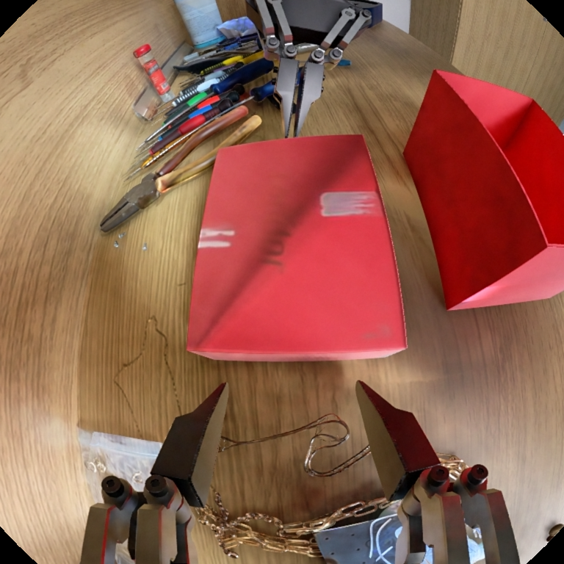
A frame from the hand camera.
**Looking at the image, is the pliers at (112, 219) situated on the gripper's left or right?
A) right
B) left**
B)

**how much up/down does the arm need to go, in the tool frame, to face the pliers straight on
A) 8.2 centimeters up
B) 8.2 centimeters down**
A)

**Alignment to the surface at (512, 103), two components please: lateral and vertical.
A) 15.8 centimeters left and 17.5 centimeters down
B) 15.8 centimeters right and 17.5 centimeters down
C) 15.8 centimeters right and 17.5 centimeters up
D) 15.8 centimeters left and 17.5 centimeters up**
C)

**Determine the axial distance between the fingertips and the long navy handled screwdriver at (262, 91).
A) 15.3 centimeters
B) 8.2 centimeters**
A)

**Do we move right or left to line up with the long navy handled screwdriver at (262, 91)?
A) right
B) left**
B)

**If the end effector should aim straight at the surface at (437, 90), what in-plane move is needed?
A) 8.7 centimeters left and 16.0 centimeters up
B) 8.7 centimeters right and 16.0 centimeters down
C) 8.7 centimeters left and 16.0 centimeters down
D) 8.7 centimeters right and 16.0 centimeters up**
D)

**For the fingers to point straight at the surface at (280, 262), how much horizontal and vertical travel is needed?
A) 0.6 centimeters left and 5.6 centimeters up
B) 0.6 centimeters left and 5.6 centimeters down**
A)

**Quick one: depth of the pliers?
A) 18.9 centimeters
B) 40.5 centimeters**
A)

